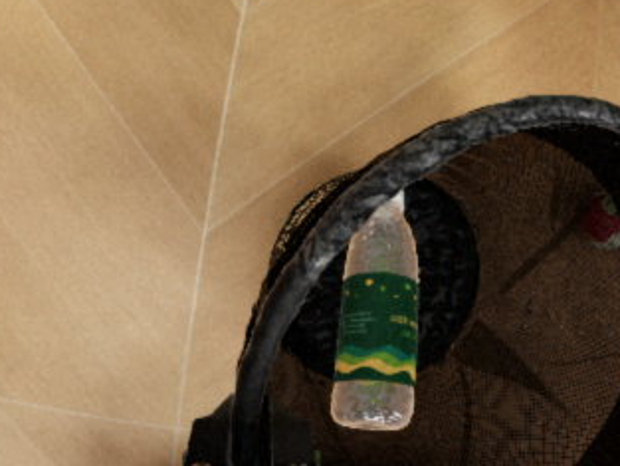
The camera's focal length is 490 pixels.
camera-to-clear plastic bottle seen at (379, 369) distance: 29.2 cm
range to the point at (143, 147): 40.1 cm
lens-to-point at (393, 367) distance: 29.4 cm
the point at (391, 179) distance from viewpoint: 13.3 cm
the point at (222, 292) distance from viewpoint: 43.5 cm
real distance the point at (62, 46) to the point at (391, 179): 36.9 cm
